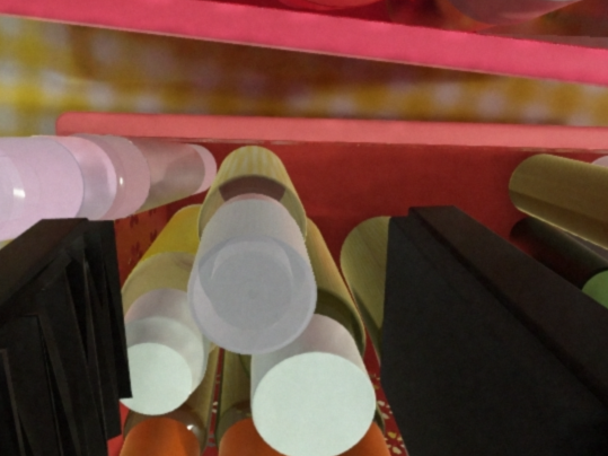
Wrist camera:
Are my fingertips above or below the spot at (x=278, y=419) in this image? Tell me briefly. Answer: The fingertips appear above the spot at (x=278, y=419) in the image.
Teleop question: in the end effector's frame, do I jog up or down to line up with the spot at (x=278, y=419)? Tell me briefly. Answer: It's down in the gripper's frame.
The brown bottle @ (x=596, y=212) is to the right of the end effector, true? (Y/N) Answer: Y.
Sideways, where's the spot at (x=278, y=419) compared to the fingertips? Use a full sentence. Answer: With respect to the gripper tips, the lateral displacement of the spot at (x=278, y=419) is 6 mm to the right.
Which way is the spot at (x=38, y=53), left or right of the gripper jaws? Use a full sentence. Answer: From the hand's current position, the spot at (x=38, y=53) is to the left.
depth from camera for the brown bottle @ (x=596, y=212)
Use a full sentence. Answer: The image puts the brown bottle @ (x=596, y=212) at a depth of 178 mm.
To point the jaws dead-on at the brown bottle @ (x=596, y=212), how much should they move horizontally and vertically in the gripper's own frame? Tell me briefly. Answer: You'd move 111 mm to the right and 13 mm down.
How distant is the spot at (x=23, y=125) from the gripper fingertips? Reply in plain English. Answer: Straight-line range from the fingertips to the spot at (x=23, y=125): 192 mm.
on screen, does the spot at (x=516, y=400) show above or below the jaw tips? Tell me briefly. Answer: The spot at (x=516, y=400) appears below the jaw tips in the picture.
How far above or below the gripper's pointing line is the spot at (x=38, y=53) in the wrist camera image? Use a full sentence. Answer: In the gripper frame, the vertical correction needed to align with the spot at (x=38, y=53) is 35 mm up.
